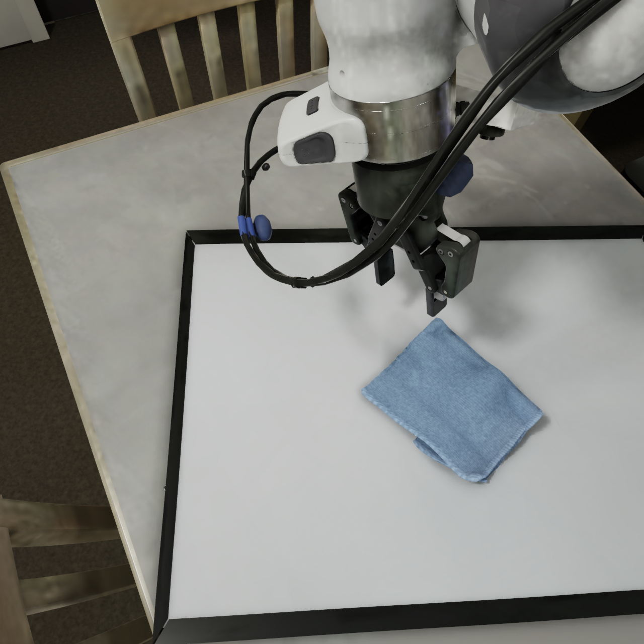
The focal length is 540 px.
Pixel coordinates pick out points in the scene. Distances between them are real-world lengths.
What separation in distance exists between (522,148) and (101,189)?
579mm

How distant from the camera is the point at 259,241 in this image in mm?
651

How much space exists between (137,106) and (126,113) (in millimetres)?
1083

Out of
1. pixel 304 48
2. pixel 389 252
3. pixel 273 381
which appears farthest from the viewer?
pixel 304 48

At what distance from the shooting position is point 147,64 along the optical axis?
75.05 inches

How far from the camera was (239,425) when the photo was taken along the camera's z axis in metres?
0.55

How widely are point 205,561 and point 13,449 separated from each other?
100.6cm

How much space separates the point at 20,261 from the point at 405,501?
139.6cm

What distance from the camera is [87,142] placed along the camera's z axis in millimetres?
727

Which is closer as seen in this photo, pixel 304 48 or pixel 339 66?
pixel 339 66

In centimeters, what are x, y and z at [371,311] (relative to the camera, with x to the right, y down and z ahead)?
(5.6, -1.2, 61.5)

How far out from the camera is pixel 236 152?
73.4 cm

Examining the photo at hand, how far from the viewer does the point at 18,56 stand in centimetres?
189.0

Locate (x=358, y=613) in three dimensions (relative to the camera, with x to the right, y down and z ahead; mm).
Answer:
(32, 256, 474)

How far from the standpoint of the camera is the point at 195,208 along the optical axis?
68.6 cm

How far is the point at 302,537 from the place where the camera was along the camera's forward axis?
19.76 inches

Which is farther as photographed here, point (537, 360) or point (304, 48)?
point (304, 48)
